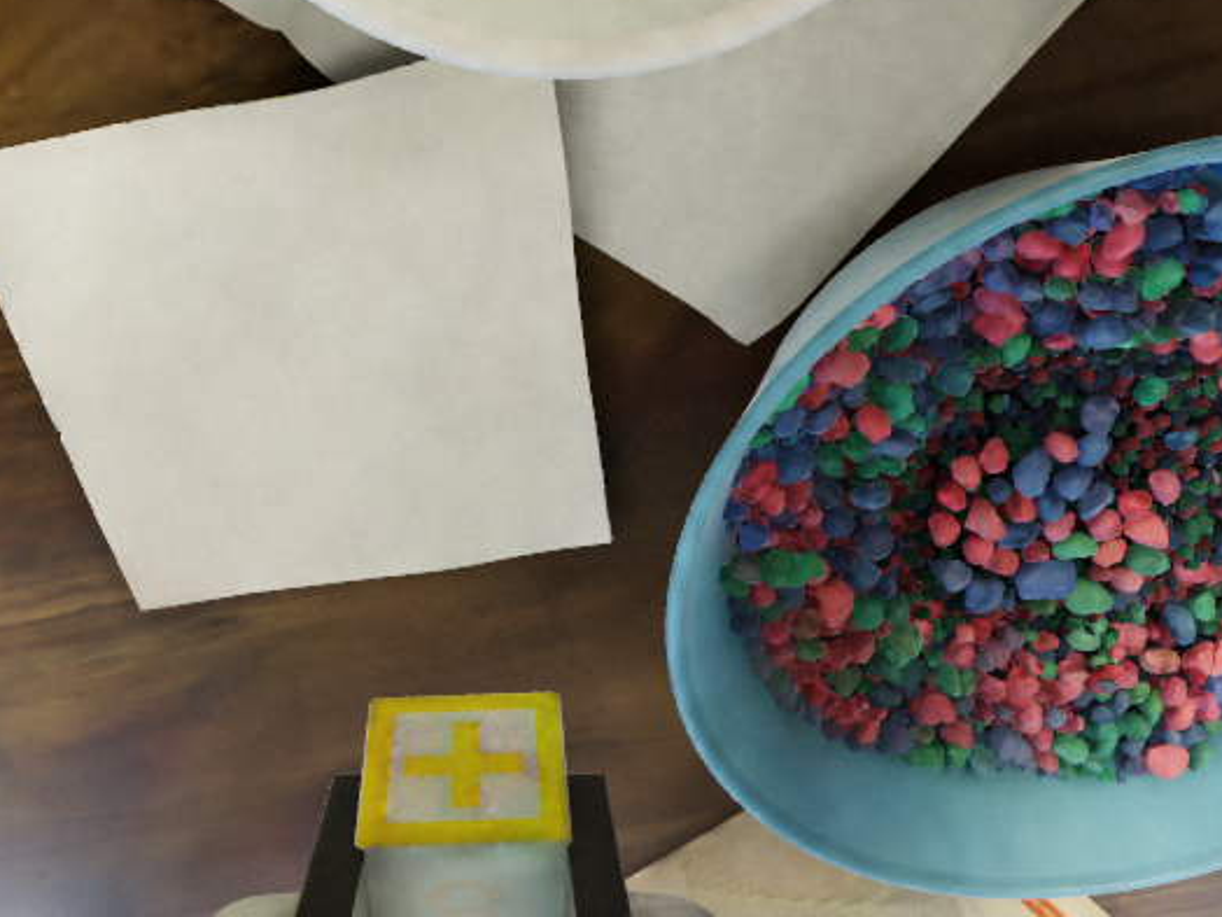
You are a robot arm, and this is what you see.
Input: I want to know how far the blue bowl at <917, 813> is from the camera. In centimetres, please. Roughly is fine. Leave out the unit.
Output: 27
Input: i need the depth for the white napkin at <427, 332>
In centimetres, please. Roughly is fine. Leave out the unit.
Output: 25
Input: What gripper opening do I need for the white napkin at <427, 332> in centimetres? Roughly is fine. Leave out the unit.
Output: 12
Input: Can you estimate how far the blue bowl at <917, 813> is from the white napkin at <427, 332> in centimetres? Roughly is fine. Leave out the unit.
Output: 16
